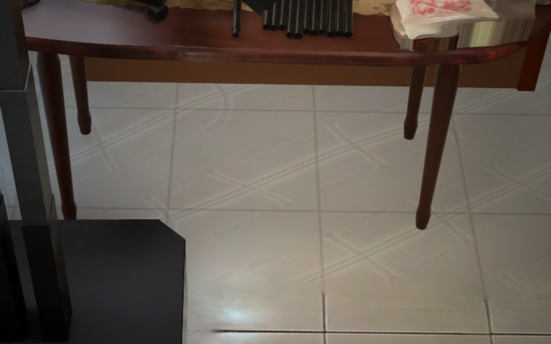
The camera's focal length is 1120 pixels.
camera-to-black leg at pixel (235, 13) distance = 2.29 metres
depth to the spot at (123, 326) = 2.31 metres
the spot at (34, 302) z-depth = 2.35 metres
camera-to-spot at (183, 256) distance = 2.45 metres
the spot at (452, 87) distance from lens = 2.52 metres
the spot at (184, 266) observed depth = 2.43 metres
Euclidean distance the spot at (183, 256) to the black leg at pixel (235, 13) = 0.55 metres
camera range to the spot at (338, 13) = 2.30 metres
